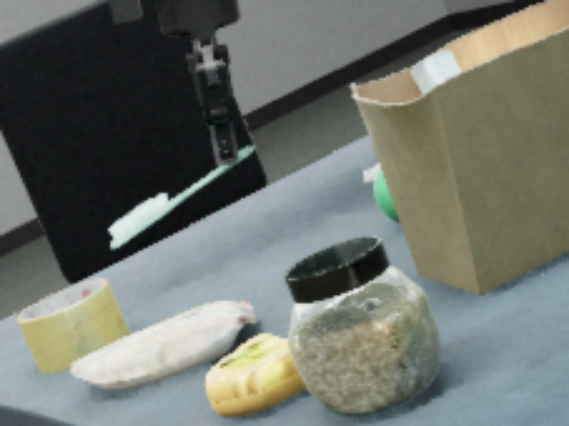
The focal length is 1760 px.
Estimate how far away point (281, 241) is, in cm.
170.7
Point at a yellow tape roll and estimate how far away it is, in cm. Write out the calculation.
Position in the image: (66, 339)
Edge pixels: (28, 346), (118, 305)
Apparent size = sqrt((118 - 28)^2 + (346 - 305)^2) = 99 px
Physical size: about 8.8 cm
Depth = focal length * physical size / apparent size = 1760 * 8.8 / 99 = 156.4 cm
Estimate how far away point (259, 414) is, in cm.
121.1
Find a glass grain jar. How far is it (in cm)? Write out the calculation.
Position in the image: (394, 354)
Edge pixels: (298, 374), (435, 320)
Apparent size = sqrt((435 - 298)^2 + (374 - 320)^2) = 147 px
Physical size: about 9.2 cm
Depth = focal length * physical size / apparent size = 1760 * 9.2 / 147 = 110.1 cm
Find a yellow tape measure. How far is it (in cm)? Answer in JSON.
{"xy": [269, 374], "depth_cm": 120.0}
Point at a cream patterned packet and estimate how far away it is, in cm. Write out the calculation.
Position in the image: (171, 337)
Edge pixels: (87, 383), (252, 313)
Apparent size = sqrt((252 - 87)^2 + (383 - 313)^2) = 179 px
Physical size: about 14.5 cm
Depth = focal length * physical size / apparent size = 1760 * 14.5 / 179 = 142.6 cm
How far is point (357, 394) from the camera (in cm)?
110.1
